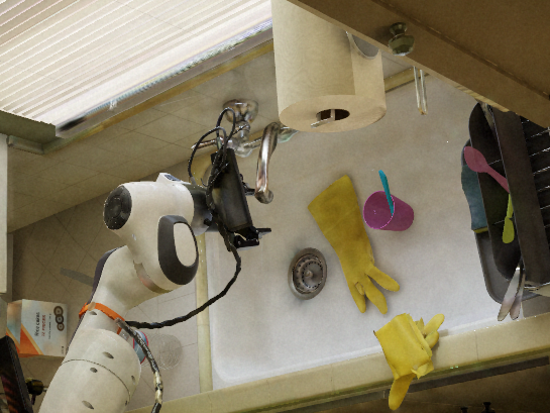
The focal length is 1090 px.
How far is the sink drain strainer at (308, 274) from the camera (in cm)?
232.7
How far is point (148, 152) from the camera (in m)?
2.317
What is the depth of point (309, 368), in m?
2.066
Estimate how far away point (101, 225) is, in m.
2.514
